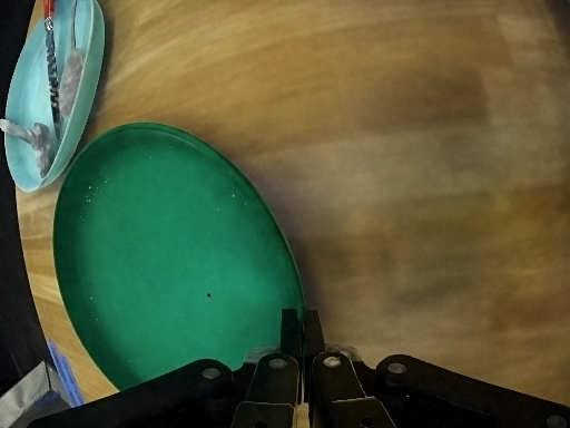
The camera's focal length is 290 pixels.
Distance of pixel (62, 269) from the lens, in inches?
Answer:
I'd estimate 6.7in.
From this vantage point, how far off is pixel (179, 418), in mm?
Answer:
Looks like 64mm.
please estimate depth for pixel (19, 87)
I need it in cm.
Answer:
It's roughly 20.5cm from the lens.
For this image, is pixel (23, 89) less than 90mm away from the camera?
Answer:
No.
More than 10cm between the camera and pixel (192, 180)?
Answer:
Yes.
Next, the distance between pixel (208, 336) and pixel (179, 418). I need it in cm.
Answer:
About 8.7cm apart.
